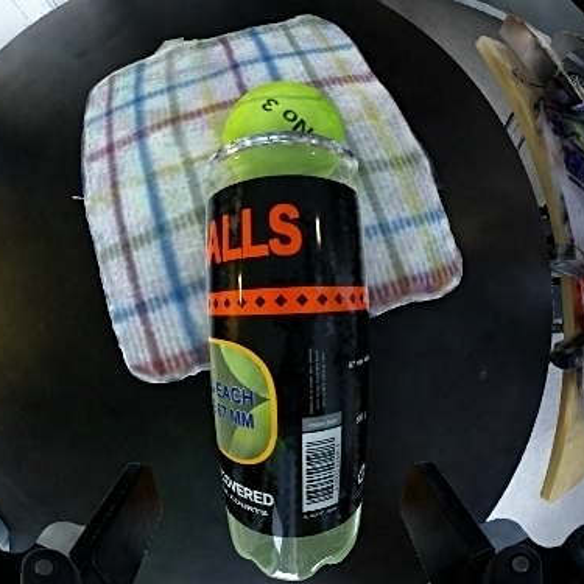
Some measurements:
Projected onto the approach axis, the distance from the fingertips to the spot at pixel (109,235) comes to 0.110 meters.
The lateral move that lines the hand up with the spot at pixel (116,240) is 0.113 meters left.
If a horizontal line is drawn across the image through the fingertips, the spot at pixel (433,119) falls above it.
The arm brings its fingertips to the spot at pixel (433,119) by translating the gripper 0.130 meters right, 0.196 meters up and 0.128 meters forward.
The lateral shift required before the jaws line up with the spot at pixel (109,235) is 0.119 meters left.
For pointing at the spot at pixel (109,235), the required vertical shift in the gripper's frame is up.
